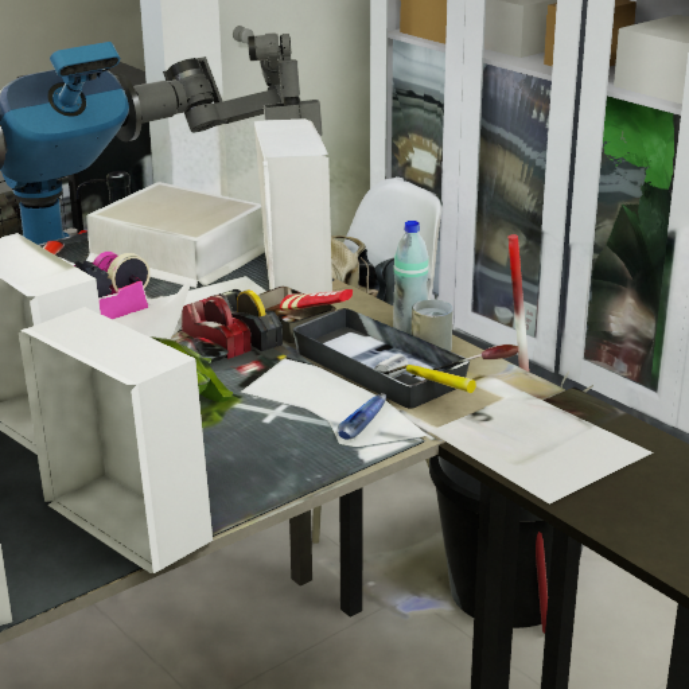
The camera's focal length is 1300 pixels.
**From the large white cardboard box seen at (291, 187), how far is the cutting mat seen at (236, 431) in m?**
0.62

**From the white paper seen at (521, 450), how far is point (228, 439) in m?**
0.50

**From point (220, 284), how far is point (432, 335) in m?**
0.56

